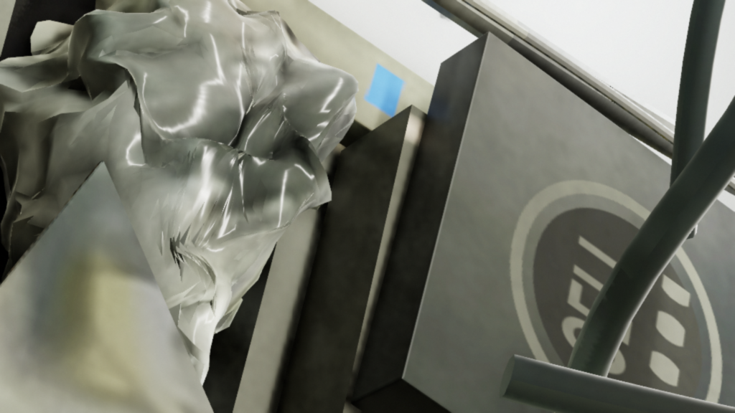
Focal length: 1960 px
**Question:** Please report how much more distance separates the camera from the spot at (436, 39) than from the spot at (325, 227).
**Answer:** 58 mm

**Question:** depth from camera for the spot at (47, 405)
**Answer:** 282 mm

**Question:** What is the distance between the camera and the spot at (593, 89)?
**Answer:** 362 mm

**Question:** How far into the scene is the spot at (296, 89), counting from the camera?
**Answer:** 330 mm

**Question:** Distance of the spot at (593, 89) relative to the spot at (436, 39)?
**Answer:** 56 mm

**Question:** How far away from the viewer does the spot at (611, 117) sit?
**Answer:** 365 mm

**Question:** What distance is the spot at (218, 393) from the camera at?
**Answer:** 334 mm

